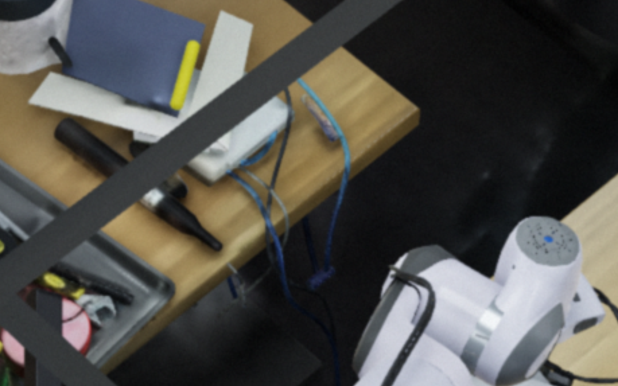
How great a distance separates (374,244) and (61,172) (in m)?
0.869

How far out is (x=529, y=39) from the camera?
5.534 metres

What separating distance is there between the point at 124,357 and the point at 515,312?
83.7 centimetres

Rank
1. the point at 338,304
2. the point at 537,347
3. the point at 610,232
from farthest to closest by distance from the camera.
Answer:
the point at 338,304 > the point at 610,232 > the point at 537,347

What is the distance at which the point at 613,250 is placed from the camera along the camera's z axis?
4404mm

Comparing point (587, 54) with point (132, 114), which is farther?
point (587, 54)

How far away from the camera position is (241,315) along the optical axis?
5.156m

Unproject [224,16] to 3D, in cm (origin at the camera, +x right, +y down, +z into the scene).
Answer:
(-11.0, -22.9, 464.3)

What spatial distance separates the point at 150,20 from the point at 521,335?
3.543 ft

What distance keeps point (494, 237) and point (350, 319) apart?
26.2 cm

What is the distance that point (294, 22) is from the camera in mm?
4698

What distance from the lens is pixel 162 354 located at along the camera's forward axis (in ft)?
16.775

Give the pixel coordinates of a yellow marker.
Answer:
[191,58]

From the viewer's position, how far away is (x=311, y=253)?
4.866 m

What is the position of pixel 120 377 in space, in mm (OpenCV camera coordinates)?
(-268, 262, 5088)

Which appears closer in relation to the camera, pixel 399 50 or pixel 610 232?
pixel 610 232

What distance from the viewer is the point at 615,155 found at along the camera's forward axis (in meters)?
5.412

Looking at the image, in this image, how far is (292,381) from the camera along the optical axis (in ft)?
16.714
